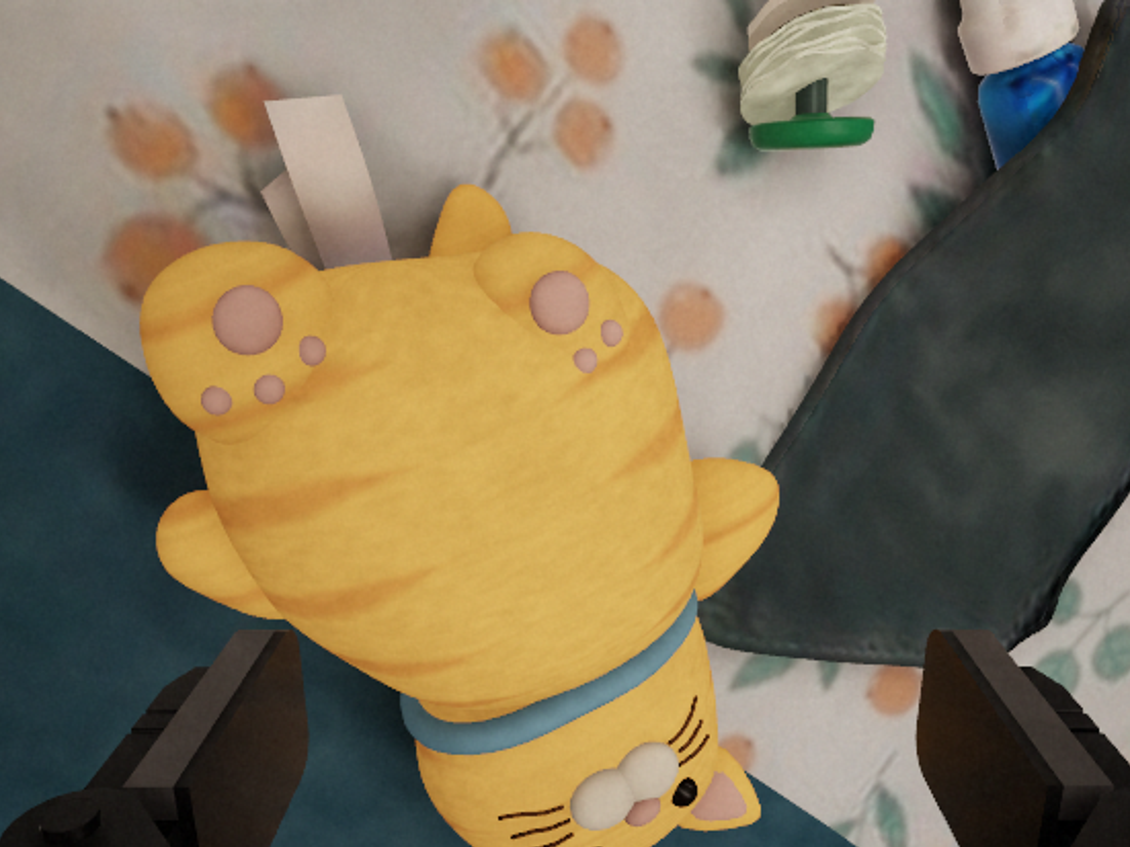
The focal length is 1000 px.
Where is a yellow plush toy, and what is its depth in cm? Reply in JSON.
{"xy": [376, 491], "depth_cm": 21.5}
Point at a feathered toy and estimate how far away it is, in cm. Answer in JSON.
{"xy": [798, 70], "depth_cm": 28.9}
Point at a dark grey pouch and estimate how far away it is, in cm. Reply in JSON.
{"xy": [1063, 290], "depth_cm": 34.0}
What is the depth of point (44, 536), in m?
0.280
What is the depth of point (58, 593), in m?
0.285
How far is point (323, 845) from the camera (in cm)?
33.8
